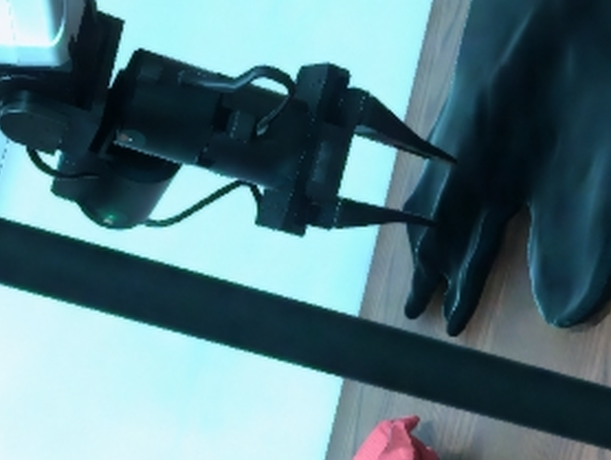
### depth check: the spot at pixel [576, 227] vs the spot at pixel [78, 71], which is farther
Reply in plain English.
Out of the spot at pixel [576, 227] and the spot at pixel [78, 71], the one further from the camera is the spot at pixel [576, 227].

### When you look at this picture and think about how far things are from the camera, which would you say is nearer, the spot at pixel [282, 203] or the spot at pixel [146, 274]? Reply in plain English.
Comparing how far the spot at pixel [282, 203] and the spot at pixel [146, 274] are from the camera, the nearer is the spot at pixel [146, 274].

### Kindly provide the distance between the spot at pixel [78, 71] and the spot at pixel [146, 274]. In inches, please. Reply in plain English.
The spot at pixel [146, 274] lies at a distance from the spot at pixel [78, 71] of about 11 in.

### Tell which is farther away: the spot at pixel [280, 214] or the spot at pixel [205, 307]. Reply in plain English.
Checking the spot at pixel [280, 214] against the spot at pixel [205, 307], the farther from the camera turns out to be the spot at pixel [280, 214].

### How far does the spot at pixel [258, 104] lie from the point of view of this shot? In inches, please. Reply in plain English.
The camera depth at the spot at pixel [258, 104] is 34 in.

